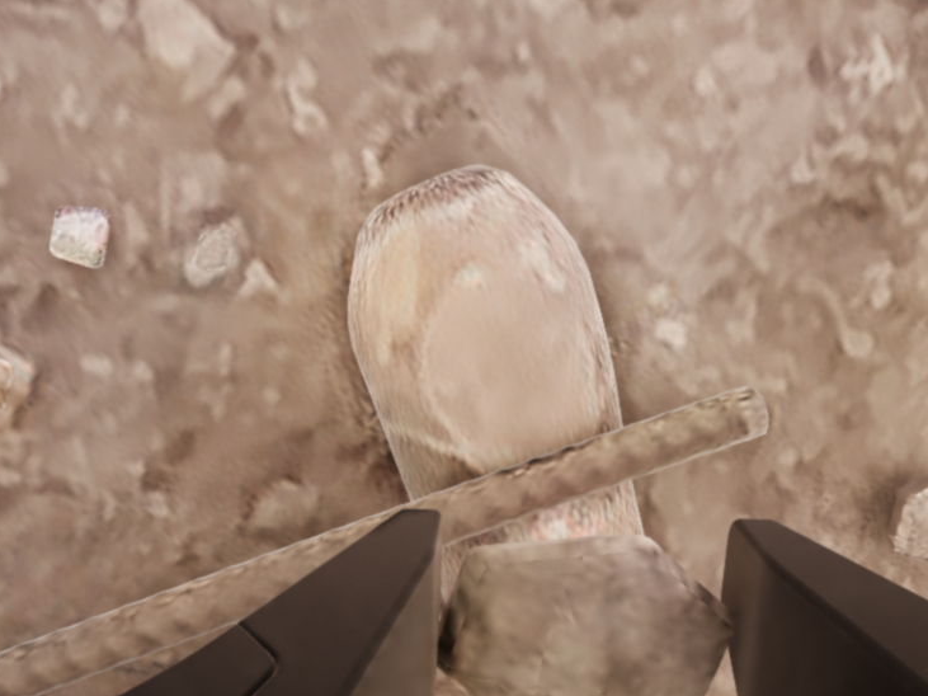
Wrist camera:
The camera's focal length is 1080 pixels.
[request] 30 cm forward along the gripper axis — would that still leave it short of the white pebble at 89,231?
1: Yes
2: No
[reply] 2
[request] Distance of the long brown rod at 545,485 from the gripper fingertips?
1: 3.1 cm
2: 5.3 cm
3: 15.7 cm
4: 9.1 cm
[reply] 4
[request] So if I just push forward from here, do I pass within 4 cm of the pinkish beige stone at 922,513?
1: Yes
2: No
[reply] 2
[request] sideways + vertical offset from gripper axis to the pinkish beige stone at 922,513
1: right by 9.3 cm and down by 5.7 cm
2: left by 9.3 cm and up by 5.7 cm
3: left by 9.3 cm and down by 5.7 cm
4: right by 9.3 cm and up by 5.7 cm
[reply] 1
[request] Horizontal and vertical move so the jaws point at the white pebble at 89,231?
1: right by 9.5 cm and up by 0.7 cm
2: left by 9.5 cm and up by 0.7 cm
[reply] 2
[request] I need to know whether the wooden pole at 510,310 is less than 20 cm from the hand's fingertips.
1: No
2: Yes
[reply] 2
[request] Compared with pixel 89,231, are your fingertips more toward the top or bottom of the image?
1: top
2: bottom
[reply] 2
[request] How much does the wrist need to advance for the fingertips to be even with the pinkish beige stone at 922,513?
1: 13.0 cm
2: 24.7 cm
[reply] 1
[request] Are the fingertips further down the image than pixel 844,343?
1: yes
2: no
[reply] 1
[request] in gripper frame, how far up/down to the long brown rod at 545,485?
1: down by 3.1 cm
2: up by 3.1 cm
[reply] 1
